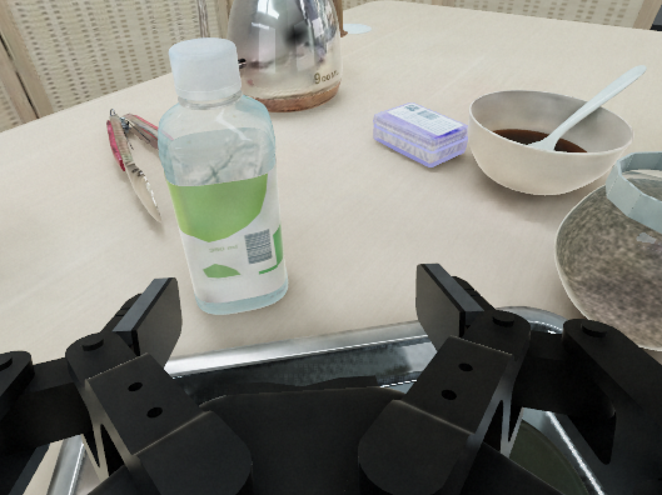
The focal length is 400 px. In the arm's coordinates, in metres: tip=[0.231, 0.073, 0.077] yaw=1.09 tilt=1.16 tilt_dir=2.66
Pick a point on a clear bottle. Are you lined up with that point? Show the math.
Clear bottle: at (248, 270)
Where the gripper would land if lowered straight down: (303, 398)
Offset right in the picture ≈ -0.028 m
Offset up in the picture ≈ 0.056 m
Picture right, in the arm's axes = (cos(yaw), sin(yaw)) = (cos(1.09), sin(1.09)) = (0.462, 0.887)
Picture up, in the arm's axes = (-sin(yaw), cos(yaw)) = (-0.887, 0.462)
Move = offset right × picture right + offset up × picture up = -0.028 × (0.462, 0.887) + 0.056 × (-0.887, 0.462) = (-0.063, 0.001) m
Target = tip + move = (0.231, 0.073) + (-0.063, 0.001) = (0.168, 0.074) m
Length of the move = √((-0.063)² + 0.001²) = 0.063 m
Lined up (within 0.02 m)? 0.063 ≥ 0.02, so no
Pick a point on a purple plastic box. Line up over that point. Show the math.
Purple plastic box: at (416, 133)
Where the gripper would land if lowered straight down: (303, 398)
Offset right in the picture ≈ 0.114 m
Offset up in the picture ≈ 0.224 m
Picture right, in the arm's axes = (cos(yaw), sin(yaw)) = (cos(1.09), sin(1.09)) = (0.462, 0.887)
Picture up, in the arm's axes = (-sin(yaw), cos(yaw)) = (-0.887, 0.462)
Move = offset right × picture right + offset up × picture up = 0.114 × (0.462, 0.887) + 0.224 × (-0.887, 0.462) = (-0.146, 0.205) m
Target = tip + move = (0.231, 0.073) + (-0.146, 0.205) = (0.085, 0.278) m
Length of the move = √((-0.146)² + 0.205²) = 0.252 m
Lined up to begin with (within 0.02 m)? 0.252 ≥ 0.02, so no
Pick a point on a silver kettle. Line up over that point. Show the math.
Silver kettle: at (272, 25)
Where the gripper would land if lowered straight down: (303, 398)
Offset right in the picture ≈ -0.015 m
Offset up in the picture ≈ 0.347 m
Picture right, in the arm's axes = (cos(yaw), sin(yaw)) = (cos(1.09), sin(1.09)) = (0.462, 0.887)
Picture up, in the arm's axes = (-sin(yaw), cos(yaw)) = (-0.887, 0.462)
Move = offset right × picture right + offset up × picture up = -0.015 × (0.462, 0.887) + 0.347 × (-0.887, 0.462) = (-0.315, 0.147) m
Target = tip + move = (0.231, 0.073) + (-0.315, 0.147) = (-0.084, 0.220) m
Length of the move = √((-0.315)² + 0.147²) = 0.348 m
Lined up to begin with (within 0.02 m)? 0.348 ≥ 0.02, so no
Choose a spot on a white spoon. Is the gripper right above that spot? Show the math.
White spoon: at (632, 74)
Where the gripper would land if lowered straight down: (303, 398)
Offset right in the picture ≈ 0.289 m
Offset up in the picture ≈ 0.220 m
Picture right, in the arm's axes = (cos(yaw), sin(yaw)) = (cos(1.09), sin(1.09)) = (0.462, 0.887)
Picture up, in the arm's axes = (-sin(yaw), cos(yaw)) = (-0.887, 0.462)
Move = offset right × picture right + offset up × picture up = 0.289 × (0.462, 0.887) + 0.220 × (-0.887, 0.462) = (-0.062, 0.358) m
Target = tip + move = (0.231, 0.073) + (-0.062, 0.358) = (0.169, 0.431) m
Length of the move = √((-0.062)² + 0.358²) = 0.363 m
Lined up (within 0.02 m)? 0.363 ≥ 0.02, so no
